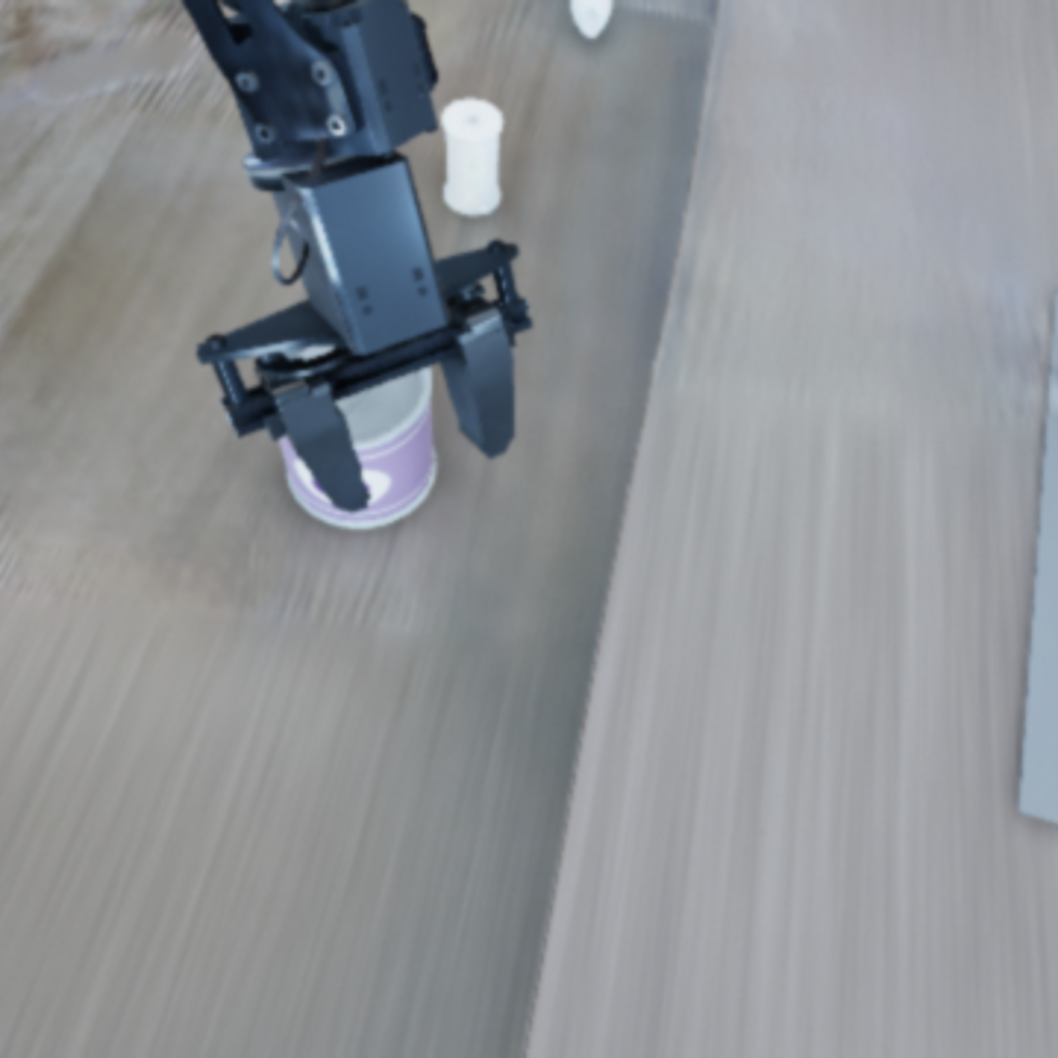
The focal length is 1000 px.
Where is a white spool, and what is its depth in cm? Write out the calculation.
Position in the image: (477, 174)
Edges: (471, 99), (471, 214)
Size in pixels = 214 − 99 = 115 px
True size ≈ 5.5 cm
Depth = focal length × true size ÷ size in pixels = 1000 × 5.5 ÷ 115 = 47.8 cm
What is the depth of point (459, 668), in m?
0.40
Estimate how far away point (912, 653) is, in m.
0.29
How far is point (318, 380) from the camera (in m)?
0.30
